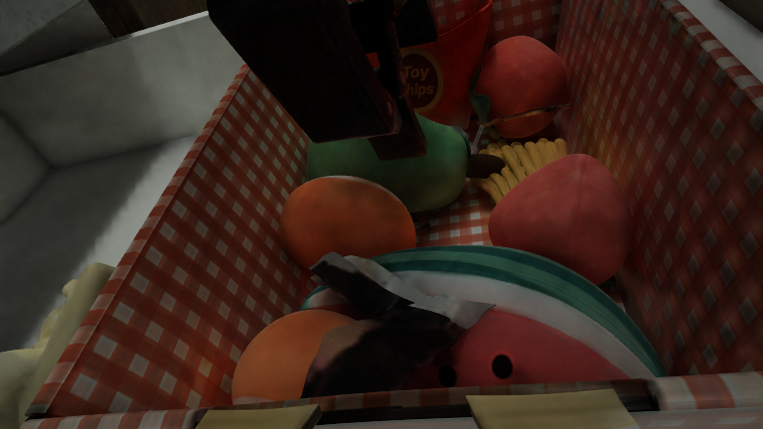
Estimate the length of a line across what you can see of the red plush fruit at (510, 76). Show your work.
True size ≈ 5.1 cm
Opposite edges: (469, 86), (564, 64)
Apparent size = √((564 - 469)² + (86 - 64)²) = 98 px
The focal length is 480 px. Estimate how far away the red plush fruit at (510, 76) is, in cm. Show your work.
Depth = focal length × true size / apparent size = 480 × 5.1 / 98 = 25.0 cm
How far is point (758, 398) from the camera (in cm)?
7.0
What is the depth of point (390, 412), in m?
0.085
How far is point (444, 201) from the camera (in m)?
0.241
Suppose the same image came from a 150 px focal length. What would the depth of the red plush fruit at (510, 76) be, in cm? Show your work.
Depth = focal length × true size / apparent size = 150 × 5.1 / 98 = 7.8 cm
